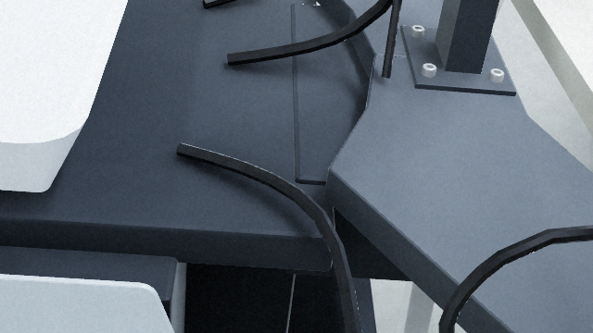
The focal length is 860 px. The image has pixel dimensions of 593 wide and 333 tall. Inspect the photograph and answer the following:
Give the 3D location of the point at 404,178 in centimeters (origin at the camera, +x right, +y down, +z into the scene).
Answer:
(5.2, 0.6, 41.8)

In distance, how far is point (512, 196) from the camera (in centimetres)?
41.5

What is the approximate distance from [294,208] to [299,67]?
140 millimetres

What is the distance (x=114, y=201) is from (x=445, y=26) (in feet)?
0.74

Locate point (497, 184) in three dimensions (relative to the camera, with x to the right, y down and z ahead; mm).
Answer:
(98, 9, 422)

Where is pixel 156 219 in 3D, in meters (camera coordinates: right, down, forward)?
(-0.066, 0.025, 0.409)

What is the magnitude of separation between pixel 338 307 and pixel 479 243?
0.39m

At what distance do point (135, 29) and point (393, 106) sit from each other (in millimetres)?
192

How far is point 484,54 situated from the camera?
0.50 meters

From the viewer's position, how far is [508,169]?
43.4 centimetres

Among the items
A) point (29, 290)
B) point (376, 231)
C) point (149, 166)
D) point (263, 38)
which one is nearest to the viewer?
point (29, 290)

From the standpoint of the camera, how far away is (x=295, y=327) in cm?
73.0

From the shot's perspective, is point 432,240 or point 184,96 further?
point 184,96

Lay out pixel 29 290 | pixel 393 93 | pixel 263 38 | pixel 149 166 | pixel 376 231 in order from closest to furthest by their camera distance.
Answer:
pixel 29 290, pixel 376 231, pixel 149 166, pixel 393 93, pixel 263 38

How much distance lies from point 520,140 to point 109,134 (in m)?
0.22

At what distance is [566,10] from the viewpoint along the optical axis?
27.77 inches

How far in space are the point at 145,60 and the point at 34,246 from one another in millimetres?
164

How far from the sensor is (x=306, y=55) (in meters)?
0.55

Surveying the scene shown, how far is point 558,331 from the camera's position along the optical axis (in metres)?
0.34

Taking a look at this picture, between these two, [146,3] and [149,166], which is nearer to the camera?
[149,166]

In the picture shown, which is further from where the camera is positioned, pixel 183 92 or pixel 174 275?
pixel 183 92

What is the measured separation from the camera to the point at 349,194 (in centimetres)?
41.0

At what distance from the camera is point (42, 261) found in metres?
0.40
